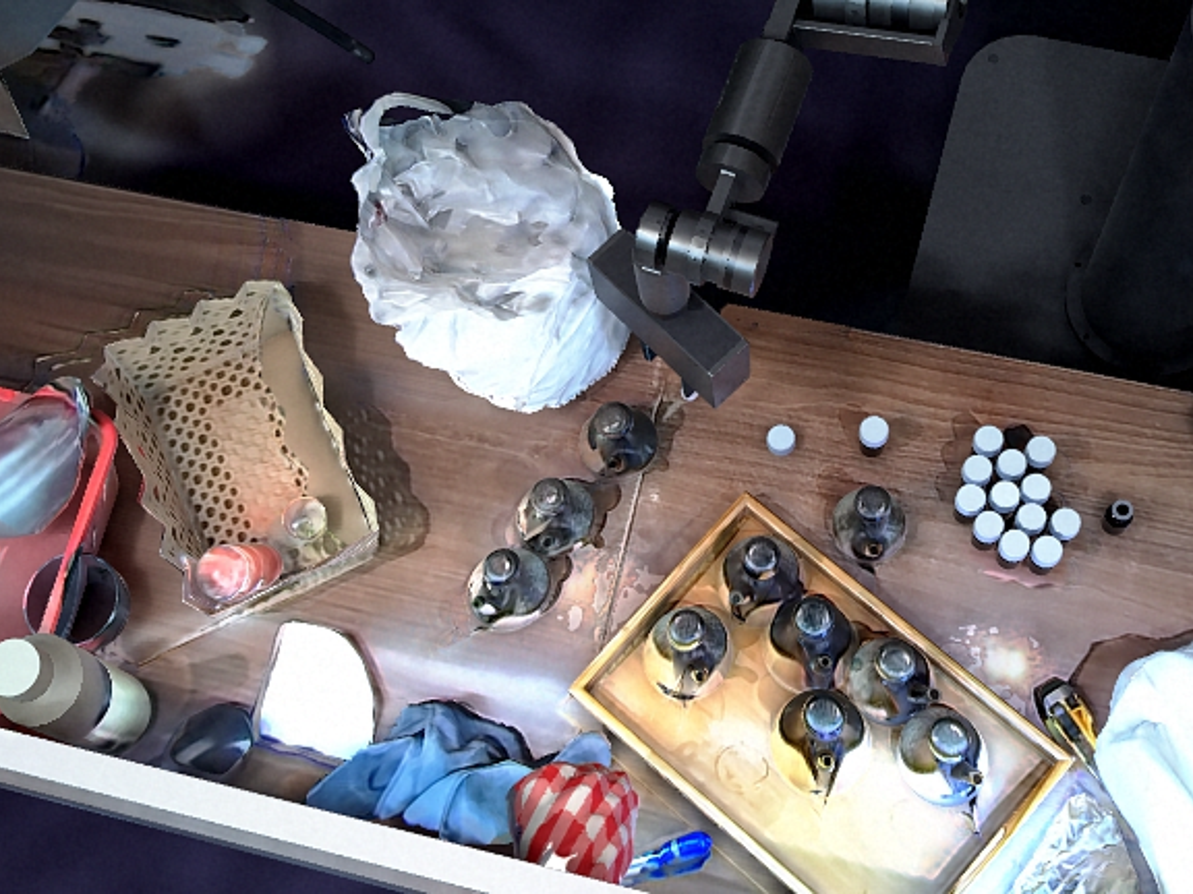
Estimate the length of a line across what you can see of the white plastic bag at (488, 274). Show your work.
Physical span ≈ 27.9 cm
Edge pixels: (479, 103), (496, 405)
Span in pixels = sqrt((496 - 479)^2 + (405 - 103)^2) = 302 px
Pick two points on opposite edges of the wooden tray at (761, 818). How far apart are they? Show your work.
Physical span ≈ 38.2 cm
Edge pixels: (652, 594), (985, 867)
Span in pixels = sqrt((985 - 652)^2 + (867 - 594)^2) = 431 px
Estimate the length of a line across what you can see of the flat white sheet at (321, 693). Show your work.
Physical span ≈ 11.7 cm
Edge pixels: (309, 752), (336, 631)
Span in pixels = sqrt((336 - 309)^2 + (752 - 631)^2) = 124 px
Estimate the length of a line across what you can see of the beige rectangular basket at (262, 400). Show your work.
Physical span ≈ 20.1 cm
Edge pixels: (140, 485), (327, 410)
Span in pixels = sqrt((327 - 140)^2 + (485 - 410)^2) = 201 px
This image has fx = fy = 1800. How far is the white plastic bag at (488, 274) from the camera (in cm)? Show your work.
Depth = focal length * physical span / span in pixels = 1800 * 27.9 / 302 = 166.3 cm
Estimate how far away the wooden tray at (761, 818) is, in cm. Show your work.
Depth = focal length * physical span / span in pixels = 1800 * 38.2 / 431 = 159.5 cm
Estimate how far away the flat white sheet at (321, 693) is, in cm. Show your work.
Depth = focal length * physical span / span in pixels = 1800 * 11.7 / 124 = 169.8 cm
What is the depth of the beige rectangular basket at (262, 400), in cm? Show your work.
Depth = focal length * physical span / span in pixels = 1800 * 20.1 / 201 = 180.0 cm
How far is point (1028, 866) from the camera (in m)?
1.58
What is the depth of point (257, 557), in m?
1.70
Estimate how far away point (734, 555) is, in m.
1.67
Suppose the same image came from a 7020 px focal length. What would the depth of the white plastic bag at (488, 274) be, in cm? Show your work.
Depth = focal length * physical span / span in pixels = 7020 * 27.9 / 302 = 648.5 cm
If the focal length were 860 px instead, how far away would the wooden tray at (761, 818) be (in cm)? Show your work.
Depth = focal length * physical span / span in pixels = 860 * 38.2 / 431 = 76.2 cm
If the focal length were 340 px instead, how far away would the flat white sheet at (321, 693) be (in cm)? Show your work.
Depth = focal length * physical span / span in pixels = 340 * 11.7 / 124 = 32.1 cm
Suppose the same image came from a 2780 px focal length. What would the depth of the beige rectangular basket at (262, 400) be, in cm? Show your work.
Depth = focal length * physical span / span in pixels = 2780 * 20.1 / 201 = 278.0 cm
